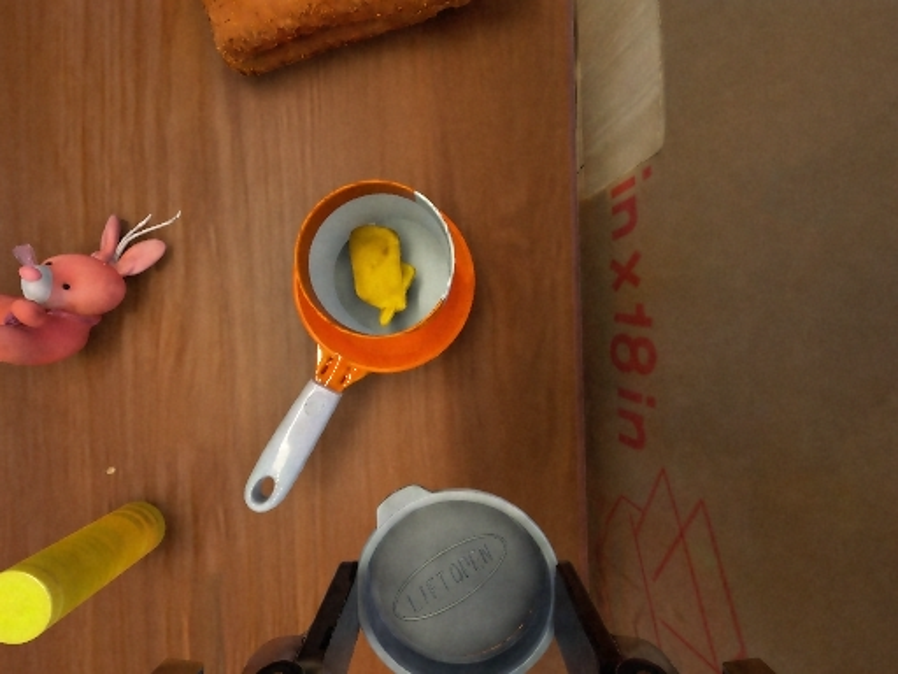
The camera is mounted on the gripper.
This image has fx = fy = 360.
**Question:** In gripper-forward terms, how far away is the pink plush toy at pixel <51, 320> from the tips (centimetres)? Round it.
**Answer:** Around 5 centimetres to go.

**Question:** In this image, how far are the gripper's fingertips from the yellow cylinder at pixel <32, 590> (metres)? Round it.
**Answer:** It measures 0.17 metres.

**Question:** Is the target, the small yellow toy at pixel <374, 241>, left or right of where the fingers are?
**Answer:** Should be left.

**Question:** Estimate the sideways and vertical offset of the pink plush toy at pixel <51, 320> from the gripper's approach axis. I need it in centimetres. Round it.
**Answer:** The sideways and vertical offset from the gripper's axis to the pink plush toy at pixel <51, 320> is 20 centimetres to the left and 9 centimetres up.

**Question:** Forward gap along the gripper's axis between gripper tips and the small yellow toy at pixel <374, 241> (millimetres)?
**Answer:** About 61 millimetres, forward only.

